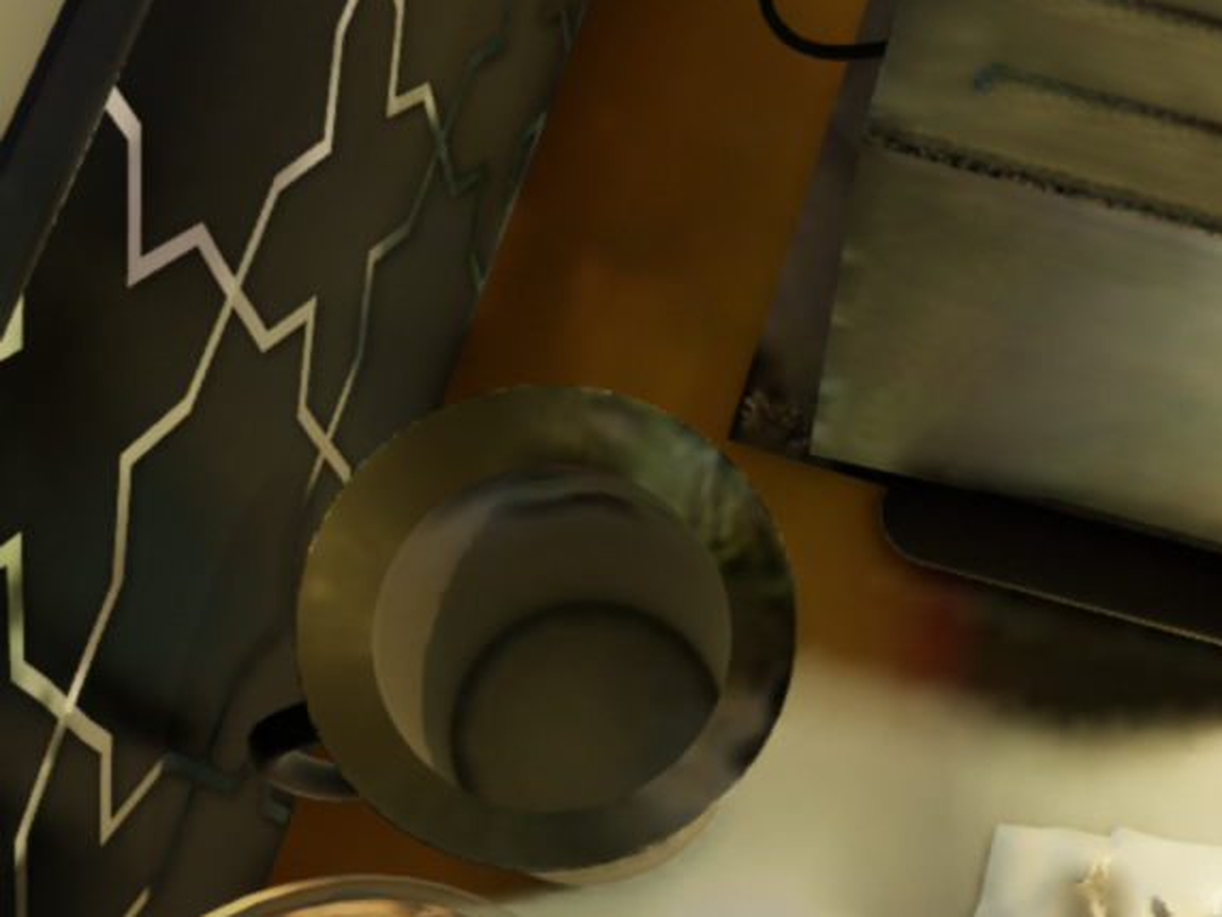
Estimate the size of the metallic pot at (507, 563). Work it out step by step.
Physical span ≈ 13.1 cm
Opposite edges: (307, 548), (783, 707)
Span in pixels = √((783 − 307)² + (707 − 548)²) = 502 px
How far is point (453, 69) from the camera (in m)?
0.555
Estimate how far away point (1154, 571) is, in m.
0.648
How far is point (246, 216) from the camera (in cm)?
42.6
